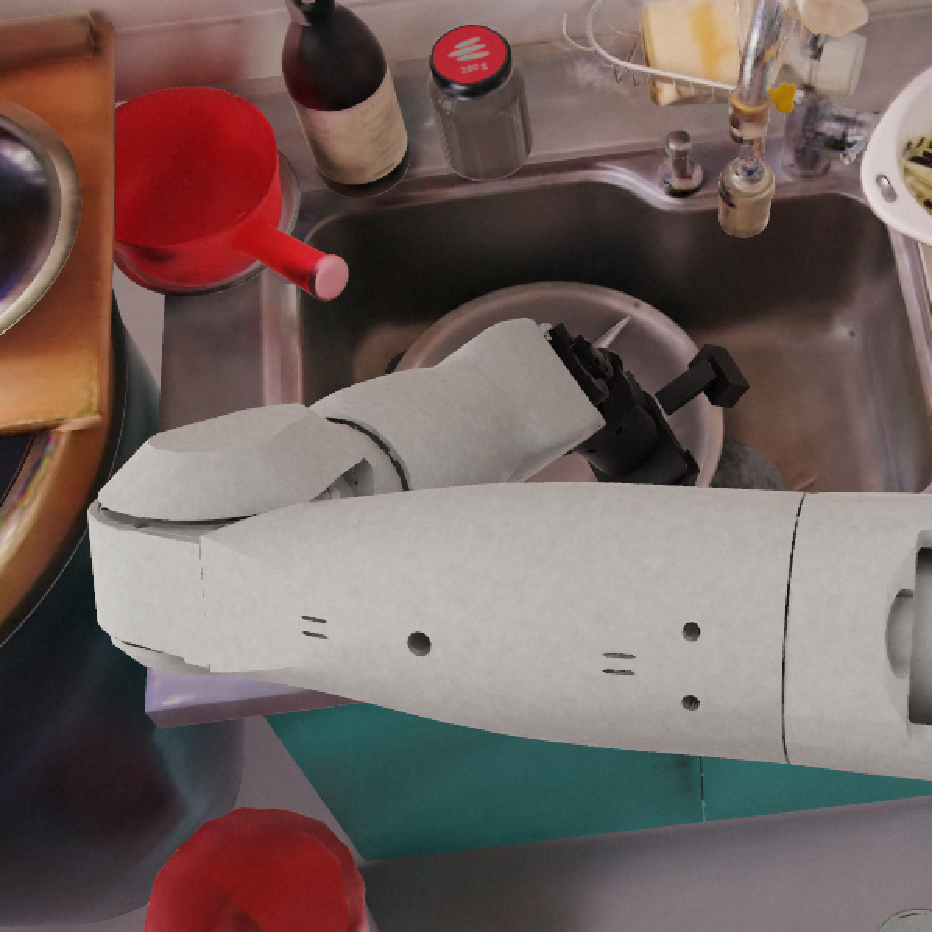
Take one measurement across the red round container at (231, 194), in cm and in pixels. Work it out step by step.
Actual size ≈ 16.6 cm
Endpoints: (231, 277), (233, 93)
Apparent size = sqrt((233 - 231)^2 + (277 - 93)^2) = 184 px
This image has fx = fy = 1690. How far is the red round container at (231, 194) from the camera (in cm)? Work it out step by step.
Depth = focal length * actual size / apparent size = 1690 * 16.6 / 184 = 152.5 cm
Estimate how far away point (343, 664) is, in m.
0.716
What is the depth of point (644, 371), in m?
1.695
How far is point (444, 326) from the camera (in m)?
1.661
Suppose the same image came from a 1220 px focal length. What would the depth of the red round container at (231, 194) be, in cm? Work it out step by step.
Depth = focal length * actual size / apparent size = 1220 * 16.6 / 184 = 110.1 cm
